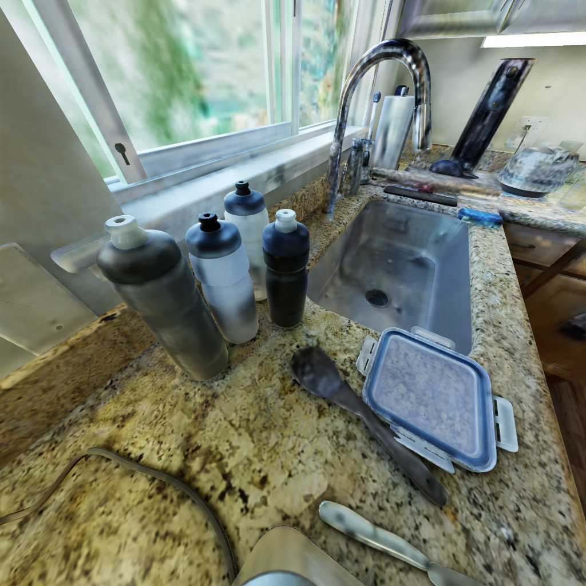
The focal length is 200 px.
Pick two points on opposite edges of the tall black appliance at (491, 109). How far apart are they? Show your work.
Real size ~ 13.8 cm
Edges: (477, 102), (504, 117)
Size in pixels = sqrt((504 - 477)**2 + (117 - 102)**2) = 31 px
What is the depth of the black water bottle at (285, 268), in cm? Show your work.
Real size ~ 6.4 cm
Edges: (266, 268), (306, 268)
Size in pixels = 306 - 266 = 40 px
Distance from the camera = focal length * real size / size in pixels = 200 * 6.4 / 40 = 32.0 cm
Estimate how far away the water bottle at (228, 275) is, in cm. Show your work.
Real size ~ 7.0 cm
Edges: (201, 284), (248, 270)
Size in pixels = sqrt((248 - 201)**2 + (284 - 270)**2) = 49 px
Distance from the camera = focal length * real size / size in pixels = 200 * 7.0 / 49 = 28.6 cm
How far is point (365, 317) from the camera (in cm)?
74.1
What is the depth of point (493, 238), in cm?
66.7
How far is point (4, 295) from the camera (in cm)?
21.4
